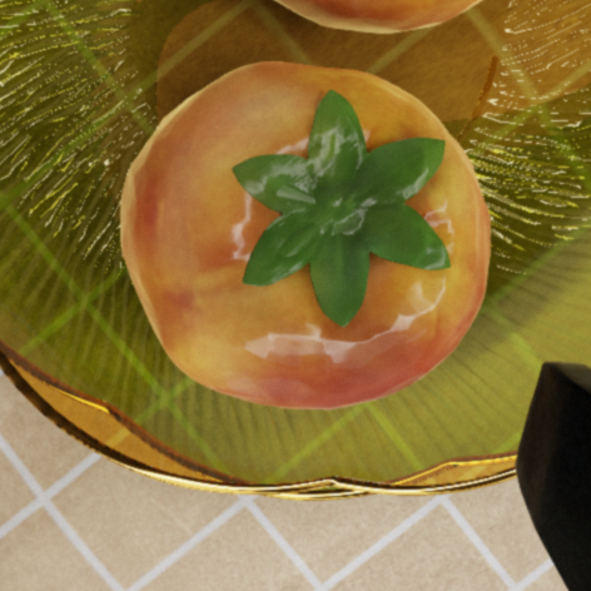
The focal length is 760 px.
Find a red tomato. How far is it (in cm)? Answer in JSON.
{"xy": [268, 188], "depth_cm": 14.8}
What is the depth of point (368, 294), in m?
0.15
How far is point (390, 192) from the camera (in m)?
0.15
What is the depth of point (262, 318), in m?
0.15
